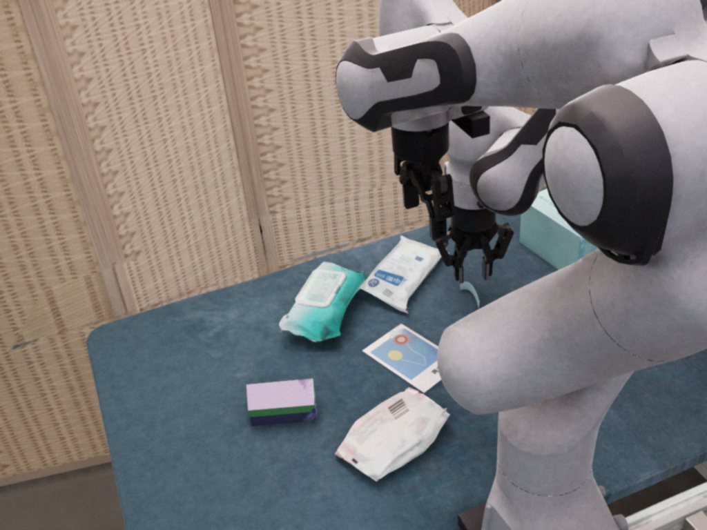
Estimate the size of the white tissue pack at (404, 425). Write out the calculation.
Physical span ≈ 16.6 cm
Endpoints: (350, 464), (436, 403)
Span in pixels = √((436 - 350)² + (464 - 403)²) = 105 px
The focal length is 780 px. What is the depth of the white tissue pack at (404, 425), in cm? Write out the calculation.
Distance from the camera = focal length × physical span / span in pixels = 780 × 16.6 / 105 = 123.3 cm
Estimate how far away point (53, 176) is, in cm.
162.9
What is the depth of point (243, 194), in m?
2.127
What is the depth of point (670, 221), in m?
0.498
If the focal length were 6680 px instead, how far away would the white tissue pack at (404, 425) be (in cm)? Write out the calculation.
Distance from the camera = focal length × physical span / span in pixels = 6680 × 16.6 / 105 = 1056.1 cm
